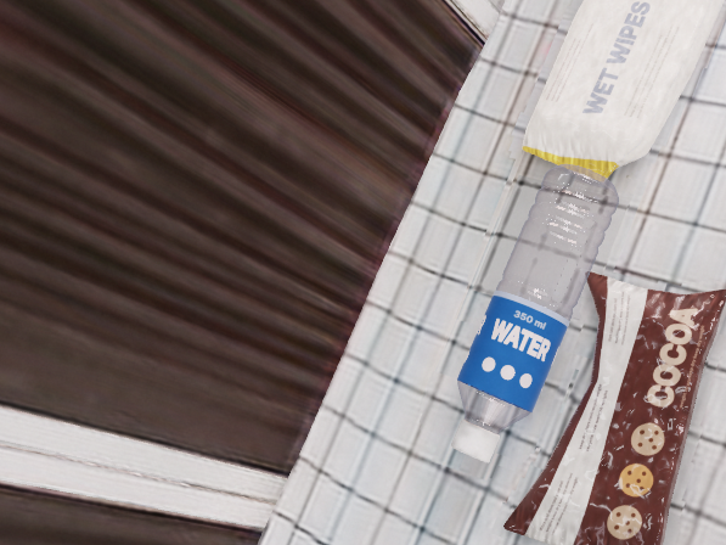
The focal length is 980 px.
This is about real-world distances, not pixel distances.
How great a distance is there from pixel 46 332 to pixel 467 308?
322mm

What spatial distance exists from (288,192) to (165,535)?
29.3 centimetres

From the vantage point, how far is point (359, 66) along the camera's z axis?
2.797ft

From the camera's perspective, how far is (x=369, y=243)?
2.984 feet

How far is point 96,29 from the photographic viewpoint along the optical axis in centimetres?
66.1

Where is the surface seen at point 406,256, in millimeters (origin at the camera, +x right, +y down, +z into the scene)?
(37, -14, 823)

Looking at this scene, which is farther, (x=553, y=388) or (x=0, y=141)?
(x=553, y=388)

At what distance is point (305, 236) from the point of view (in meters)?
0.849

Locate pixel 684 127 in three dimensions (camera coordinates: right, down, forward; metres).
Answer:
(0.245, -0.111, 0.734)

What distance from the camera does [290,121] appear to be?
0.808 m

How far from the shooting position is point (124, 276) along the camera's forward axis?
72.0 cm

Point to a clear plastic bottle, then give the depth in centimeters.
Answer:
(510, 320), 70.0 centimeters

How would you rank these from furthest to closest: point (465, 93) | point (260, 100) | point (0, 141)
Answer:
point (465, 93)
point (260, 100)
point (0, 141)

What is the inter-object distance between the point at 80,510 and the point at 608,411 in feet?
1.272

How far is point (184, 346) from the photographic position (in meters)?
0.775

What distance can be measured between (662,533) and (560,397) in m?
0.129

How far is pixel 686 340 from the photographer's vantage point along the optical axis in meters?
0.660

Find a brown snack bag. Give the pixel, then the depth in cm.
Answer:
[624, 507], 64.8 cm

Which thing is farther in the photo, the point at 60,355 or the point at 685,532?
the point at 60,355
